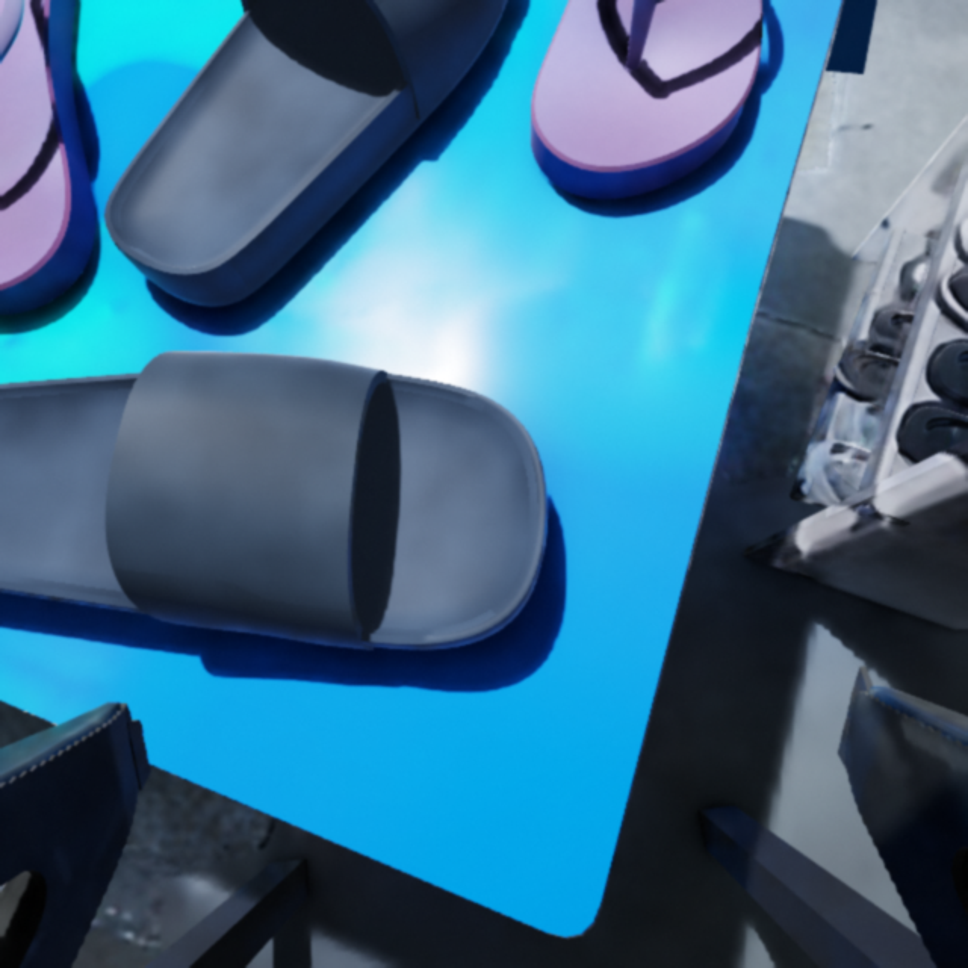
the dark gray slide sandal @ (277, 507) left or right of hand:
left
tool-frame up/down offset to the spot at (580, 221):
77 mm up
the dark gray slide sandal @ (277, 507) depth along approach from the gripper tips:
105 mm
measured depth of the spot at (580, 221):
268 mm
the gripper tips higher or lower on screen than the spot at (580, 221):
lower
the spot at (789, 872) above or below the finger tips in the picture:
below
